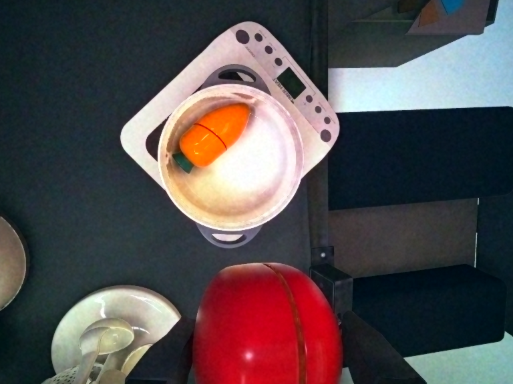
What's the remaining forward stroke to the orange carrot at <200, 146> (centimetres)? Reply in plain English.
About 16.0cm, forward only.

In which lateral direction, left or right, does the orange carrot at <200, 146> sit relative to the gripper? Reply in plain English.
The orange carrot at <200, 146>? left.

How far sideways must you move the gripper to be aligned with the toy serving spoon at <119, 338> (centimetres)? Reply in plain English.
For the toy serving spoon at <119, 338>: 14.6cm left.

